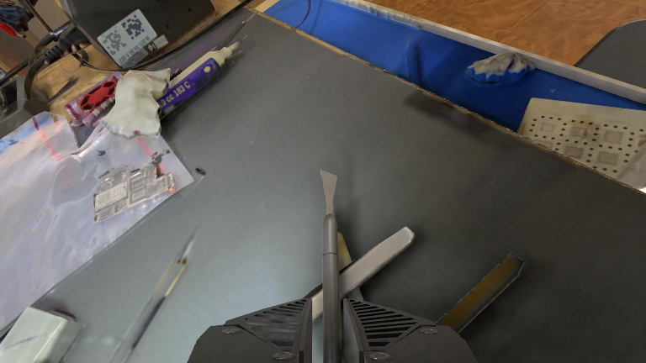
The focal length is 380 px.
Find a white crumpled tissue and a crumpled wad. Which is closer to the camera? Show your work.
White crumpled tissue: at (134, 117), depth ~ 28.8 cm
Crumpled wad: at (497, 74), depth ~ 32.0 cm
Compare the depths: 28.8 < 32.0
Closer: white crumpled tissue
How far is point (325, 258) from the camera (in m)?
0.171
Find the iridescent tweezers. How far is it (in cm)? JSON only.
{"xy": [500, 274], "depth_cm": 14.7}
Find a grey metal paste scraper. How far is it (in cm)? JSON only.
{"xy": [334, 307], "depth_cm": 15.8}
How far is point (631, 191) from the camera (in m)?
0.164
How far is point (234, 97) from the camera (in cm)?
30.7
